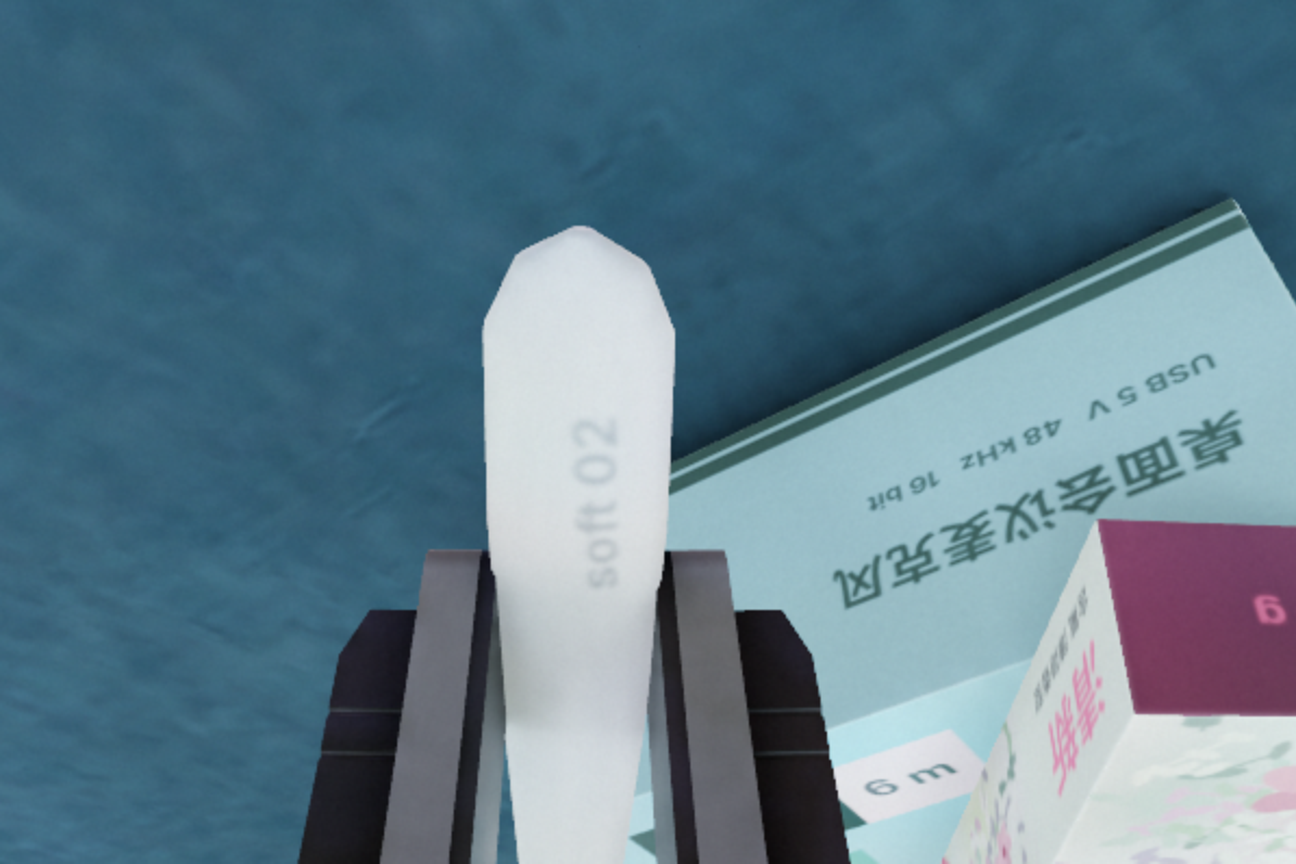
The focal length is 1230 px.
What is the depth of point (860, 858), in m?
0.262
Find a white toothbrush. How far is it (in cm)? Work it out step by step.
Position in the image: (582, 602)
Edges: (488, 544), (666, 544)
Span in pixels = 666 - 488 = 178 px
True span ≈ 1.5 cm
Depth = focal length · true span / span in pixels = 1230 · 1.5 / 178 = 10.4 cm
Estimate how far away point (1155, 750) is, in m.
0.170
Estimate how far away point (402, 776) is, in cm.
9.5
